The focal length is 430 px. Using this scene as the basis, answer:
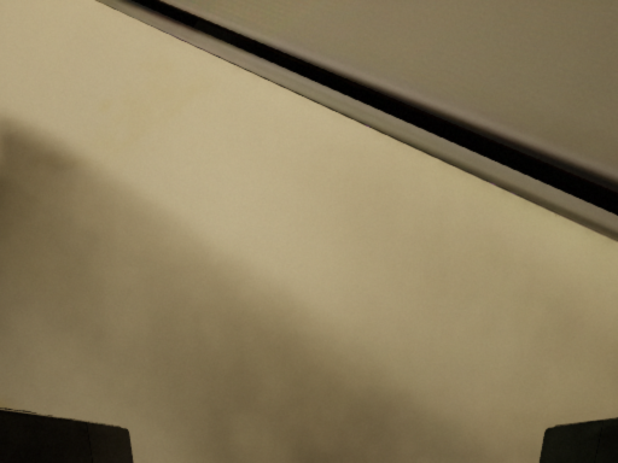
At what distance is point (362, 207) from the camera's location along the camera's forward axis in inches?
7.04

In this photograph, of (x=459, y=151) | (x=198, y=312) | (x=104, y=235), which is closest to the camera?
(x=459, y=151)

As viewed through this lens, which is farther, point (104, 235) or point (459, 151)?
point (104, 235)

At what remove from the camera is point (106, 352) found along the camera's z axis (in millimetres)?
201

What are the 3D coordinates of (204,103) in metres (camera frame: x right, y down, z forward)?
(-0.051, -0.063, 0.212)

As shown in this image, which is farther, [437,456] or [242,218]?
[242,218]

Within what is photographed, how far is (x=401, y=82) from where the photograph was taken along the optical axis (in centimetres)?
18.0

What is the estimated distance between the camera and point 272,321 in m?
0.18

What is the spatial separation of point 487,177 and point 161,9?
242 mm

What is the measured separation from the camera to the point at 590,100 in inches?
6.20

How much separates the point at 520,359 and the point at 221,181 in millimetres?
142

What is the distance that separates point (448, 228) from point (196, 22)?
0.25 meters

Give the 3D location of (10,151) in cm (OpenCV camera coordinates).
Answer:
(-16.9, -4.5, 24.5)

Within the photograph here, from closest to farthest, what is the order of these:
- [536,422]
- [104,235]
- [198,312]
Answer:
[536,422] < [198,312] < [104,235]

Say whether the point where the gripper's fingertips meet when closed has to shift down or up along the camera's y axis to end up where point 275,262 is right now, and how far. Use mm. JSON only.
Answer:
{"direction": "up", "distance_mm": 25}

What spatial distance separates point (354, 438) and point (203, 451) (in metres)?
0.06

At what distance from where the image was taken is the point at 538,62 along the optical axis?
16.5cm

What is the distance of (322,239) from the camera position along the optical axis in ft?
0.59

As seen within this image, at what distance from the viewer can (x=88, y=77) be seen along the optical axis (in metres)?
0.24

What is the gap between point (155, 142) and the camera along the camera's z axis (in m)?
0.22

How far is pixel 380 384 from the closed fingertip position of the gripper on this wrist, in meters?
0.08

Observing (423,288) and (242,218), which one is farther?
(242,218)

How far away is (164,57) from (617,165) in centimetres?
20.8

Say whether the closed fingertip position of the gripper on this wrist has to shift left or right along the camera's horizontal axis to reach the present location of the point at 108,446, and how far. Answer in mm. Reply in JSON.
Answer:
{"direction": "left", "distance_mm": 43}

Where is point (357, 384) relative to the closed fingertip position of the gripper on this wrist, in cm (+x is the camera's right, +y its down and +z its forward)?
(1.3, 2.0, 7.7)

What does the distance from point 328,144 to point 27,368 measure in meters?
0.18

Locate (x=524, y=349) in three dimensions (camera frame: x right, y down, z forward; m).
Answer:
(0.076, 0.041, 0.152)
